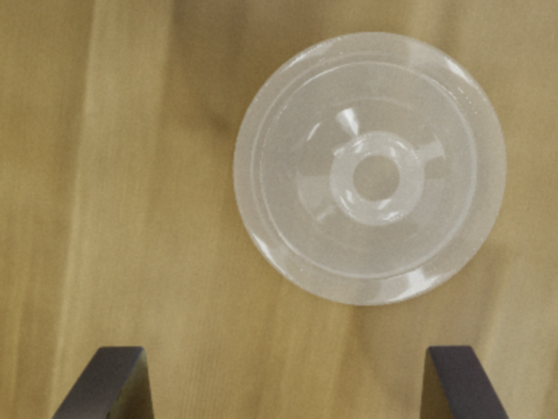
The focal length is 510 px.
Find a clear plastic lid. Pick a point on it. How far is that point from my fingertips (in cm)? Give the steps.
Where the fingertips would meet: at (287, 394), depth: about 8.7 cm
Clear plastic lid: at (366, 122), depth: about 15.9 cm
Ahead = object depth - fingertip depth = 15.9 - 8.7 = 7.2 cm
Right of the fingertips: about 2.2 cm
Down from the fingertips: about -5.9 cm
Distance = sqrt(ahead^2 + right^2 + down^2) = sqrt(7.2^2 + 2.2^2 + (-5.9)^2) = 9.6 cm
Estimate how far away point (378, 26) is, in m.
0.177
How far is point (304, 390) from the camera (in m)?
0.197
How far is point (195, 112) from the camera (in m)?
0.182
